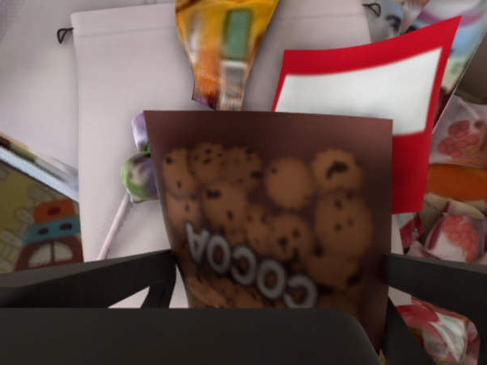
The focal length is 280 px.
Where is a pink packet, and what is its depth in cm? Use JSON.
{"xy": [469, 242], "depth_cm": 32.2}
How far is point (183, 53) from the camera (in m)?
0.16
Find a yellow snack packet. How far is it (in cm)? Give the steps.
Pixel: (216, 22)
Endpoints: (175, 15), (259, 45)
Size in pixels = sqrt((259 - 175)^2 + (45 - 15)^2) = 89 px
True size ≈ 5.1 cm
Distance from the camera = focal length * true size / size in pixels = 280 * 5.1 / 89 = 16.0 cm
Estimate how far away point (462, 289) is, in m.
0.06
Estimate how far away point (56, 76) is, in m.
0.16
